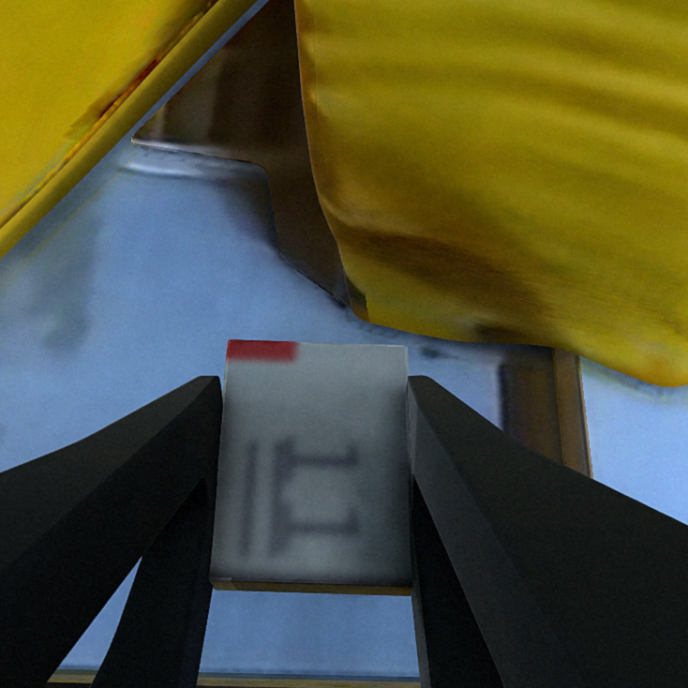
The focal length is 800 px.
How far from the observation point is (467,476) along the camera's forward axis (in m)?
0.062

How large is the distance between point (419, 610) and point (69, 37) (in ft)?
0.593

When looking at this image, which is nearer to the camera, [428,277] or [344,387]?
[344,387]

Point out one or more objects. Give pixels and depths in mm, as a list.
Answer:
- small grey block (296, 490): 102 mm

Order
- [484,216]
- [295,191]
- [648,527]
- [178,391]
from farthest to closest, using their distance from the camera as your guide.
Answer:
1. [295,191]
2. [484,216]
3. [178,391]
4. [648,527]

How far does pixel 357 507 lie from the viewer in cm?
10.1

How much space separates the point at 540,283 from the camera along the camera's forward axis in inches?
5.42

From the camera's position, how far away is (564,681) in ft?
0.125

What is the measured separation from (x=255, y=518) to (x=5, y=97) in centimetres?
15.2

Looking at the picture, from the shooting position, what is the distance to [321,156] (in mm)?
124

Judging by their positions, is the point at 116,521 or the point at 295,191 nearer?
the point at 116,521

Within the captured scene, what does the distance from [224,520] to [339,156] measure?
5.7 cm

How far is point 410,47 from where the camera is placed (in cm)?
9.8

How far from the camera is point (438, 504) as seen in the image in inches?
2.96

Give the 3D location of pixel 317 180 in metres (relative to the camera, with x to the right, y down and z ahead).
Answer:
(-0.004, -0.027, 0.133)

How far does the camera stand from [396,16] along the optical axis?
96 mm

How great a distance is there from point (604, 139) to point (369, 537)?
0.059 meters

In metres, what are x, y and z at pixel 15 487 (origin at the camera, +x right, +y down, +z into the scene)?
(-0.025, 0.011, 0.060)
